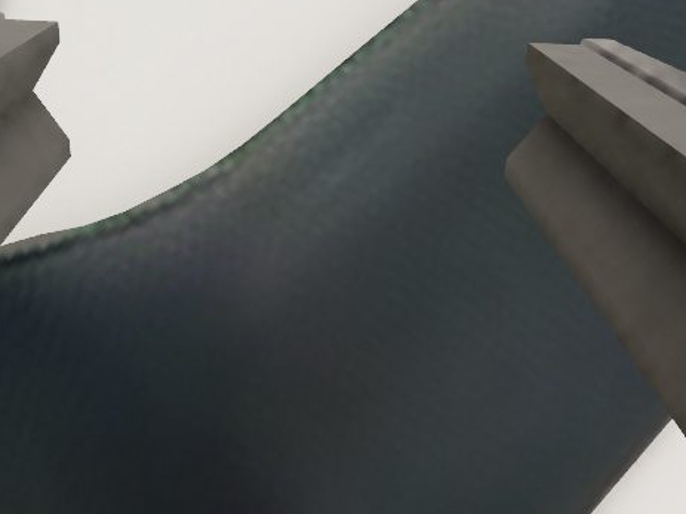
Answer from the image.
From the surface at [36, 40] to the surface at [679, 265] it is 7.6 centimeters.
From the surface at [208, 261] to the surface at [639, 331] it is 11.7 centimeters.
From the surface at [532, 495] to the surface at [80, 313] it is 10.8 centimeters.
